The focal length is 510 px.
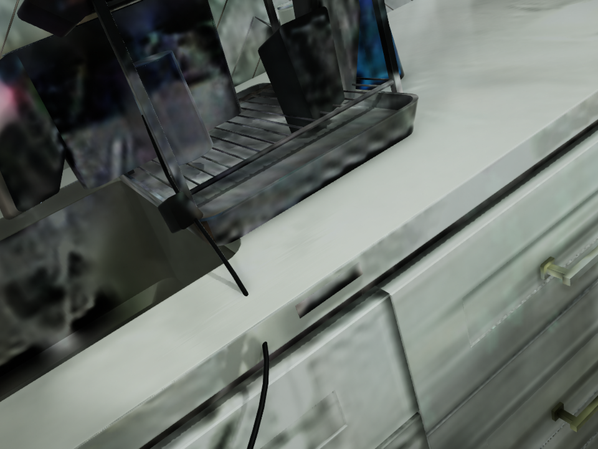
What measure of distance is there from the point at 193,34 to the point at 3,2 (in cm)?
37.5

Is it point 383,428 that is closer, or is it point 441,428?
point 383,428

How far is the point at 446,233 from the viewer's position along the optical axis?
0.484 m

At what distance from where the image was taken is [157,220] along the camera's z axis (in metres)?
0.771

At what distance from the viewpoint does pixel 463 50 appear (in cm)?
74.5

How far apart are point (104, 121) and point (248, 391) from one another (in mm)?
344

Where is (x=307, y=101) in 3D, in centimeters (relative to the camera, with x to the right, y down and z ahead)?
(0.9, -13.2, 54.9)

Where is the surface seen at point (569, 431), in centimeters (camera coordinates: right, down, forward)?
(36.1, 27.8, 71.0)

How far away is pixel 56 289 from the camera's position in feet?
2.629

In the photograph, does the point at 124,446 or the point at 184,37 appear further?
the point at 184,37

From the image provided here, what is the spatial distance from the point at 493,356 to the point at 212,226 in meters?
0.328

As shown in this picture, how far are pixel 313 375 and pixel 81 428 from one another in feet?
0.576

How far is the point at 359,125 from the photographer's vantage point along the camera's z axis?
1.843 feet

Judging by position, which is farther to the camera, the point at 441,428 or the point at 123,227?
the point at 123,227

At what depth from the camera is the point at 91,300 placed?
840 mm

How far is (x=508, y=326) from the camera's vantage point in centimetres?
55.0

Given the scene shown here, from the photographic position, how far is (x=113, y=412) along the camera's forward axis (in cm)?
31.7
